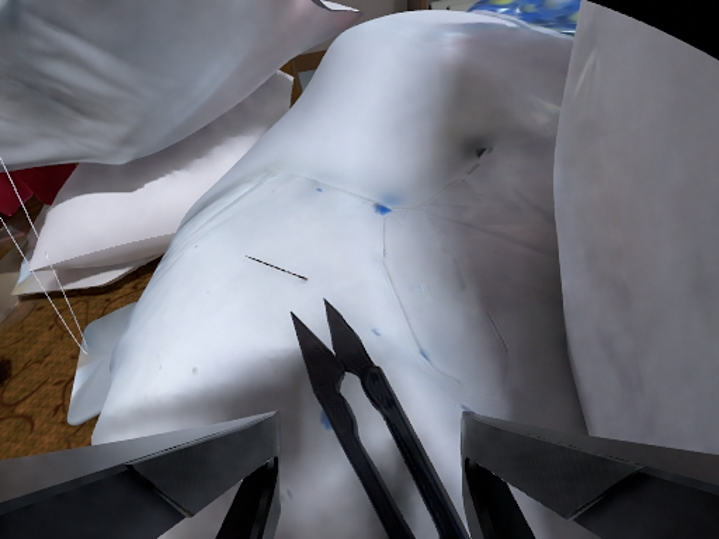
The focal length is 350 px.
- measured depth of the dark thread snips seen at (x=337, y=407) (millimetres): 137
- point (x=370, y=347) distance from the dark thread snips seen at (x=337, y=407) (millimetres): 31
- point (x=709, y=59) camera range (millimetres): 76
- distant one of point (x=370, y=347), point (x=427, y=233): point (x=427, y=233)
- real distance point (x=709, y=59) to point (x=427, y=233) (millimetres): 142
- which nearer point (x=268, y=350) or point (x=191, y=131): point (x=268, y=350)
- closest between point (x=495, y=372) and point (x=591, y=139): point (x=591, y=139)
